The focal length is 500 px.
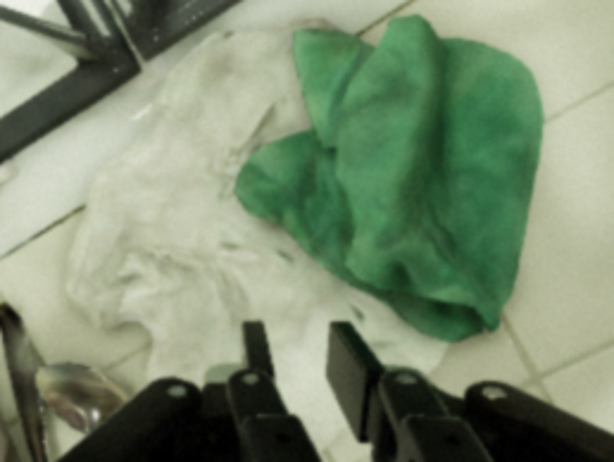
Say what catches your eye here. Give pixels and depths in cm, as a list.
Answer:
- green cloth [370, 177]: 21.0 cm

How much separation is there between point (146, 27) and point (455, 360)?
22.7 cm

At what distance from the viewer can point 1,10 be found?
0.687 feet

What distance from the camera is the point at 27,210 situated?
243mm

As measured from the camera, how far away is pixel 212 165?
241 millimetres

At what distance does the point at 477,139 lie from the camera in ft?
0.86

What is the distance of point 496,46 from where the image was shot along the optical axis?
26.3 centimetres

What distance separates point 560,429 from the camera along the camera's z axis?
0.382 ft

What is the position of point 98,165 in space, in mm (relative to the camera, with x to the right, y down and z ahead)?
(-116, -35, 247)

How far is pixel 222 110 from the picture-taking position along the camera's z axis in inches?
9.58

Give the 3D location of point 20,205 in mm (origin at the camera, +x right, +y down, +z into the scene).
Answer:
(-163, -14, 244)

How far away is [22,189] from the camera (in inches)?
9.63
